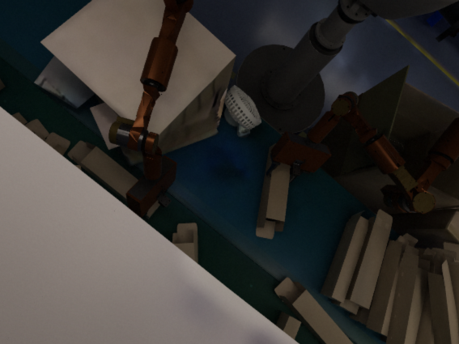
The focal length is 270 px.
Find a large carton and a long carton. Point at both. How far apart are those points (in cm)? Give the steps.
Large carton: at (175, 134), depth ≈ 82.3 cm
Long carton: at (346, 257), depth ≈ 90.2 cm
Offset across the image ≈ 67.6 cm
Depth offset = 90.2 - 82.3 = 7.9 cm
Total distance = √(offset across the image² + depth offset²) = √(67.6² + 7.9²) = 68.1 cm
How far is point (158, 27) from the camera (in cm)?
71.6
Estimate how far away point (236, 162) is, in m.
0.948
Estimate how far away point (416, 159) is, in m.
1.246
